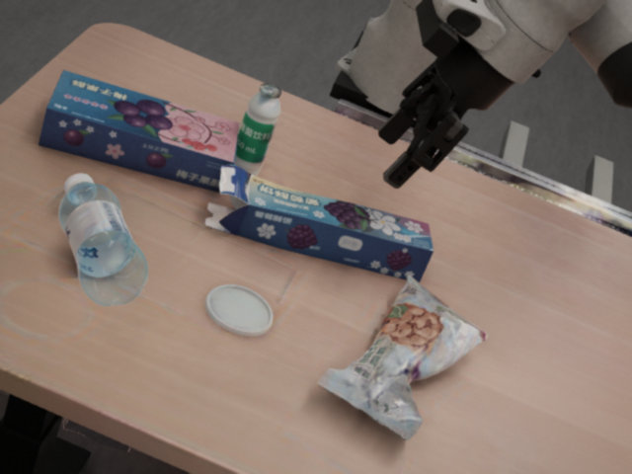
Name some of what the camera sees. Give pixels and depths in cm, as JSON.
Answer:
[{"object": "silver snack bag", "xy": [380, 386], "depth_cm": 119.8}, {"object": "white bottle", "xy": [249, 157], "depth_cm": 145.4}, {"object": "blue box", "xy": [388, 245], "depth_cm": 138.5}, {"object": "clear bottle", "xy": [82, 219], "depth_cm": 122.4}, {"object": "white round disc", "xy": [236, 310], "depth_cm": 127.1}]

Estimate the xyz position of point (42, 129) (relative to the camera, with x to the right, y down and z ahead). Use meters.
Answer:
(-0.296, -0.116, 1.384)

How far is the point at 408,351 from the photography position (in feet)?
4.088

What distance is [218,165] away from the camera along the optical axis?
1.405 m

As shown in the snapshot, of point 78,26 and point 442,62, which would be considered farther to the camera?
point 78,26

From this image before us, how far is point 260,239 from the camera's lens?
1379mm

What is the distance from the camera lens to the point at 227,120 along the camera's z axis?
147.0 cm

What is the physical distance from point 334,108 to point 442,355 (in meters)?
2.044

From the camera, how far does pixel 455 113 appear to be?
129.1cm

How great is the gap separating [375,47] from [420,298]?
502 mm

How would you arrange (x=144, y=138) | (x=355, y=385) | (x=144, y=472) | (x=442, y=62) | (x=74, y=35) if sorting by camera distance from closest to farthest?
(x=355, y=385)
(x=442, y=62)
(x=144, y=138)
(x=144, y=472)
(x=74, y=35)

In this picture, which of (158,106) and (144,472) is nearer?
(158,106)

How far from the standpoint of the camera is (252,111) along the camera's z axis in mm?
1428

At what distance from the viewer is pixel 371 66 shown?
67.34 inches

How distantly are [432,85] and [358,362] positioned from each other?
30.7 cm

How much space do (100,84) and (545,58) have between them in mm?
504

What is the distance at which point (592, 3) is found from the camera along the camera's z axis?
1224mm

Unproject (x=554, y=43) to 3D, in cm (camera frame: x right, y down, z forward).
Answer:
(23.3, -18.9, 125.1)
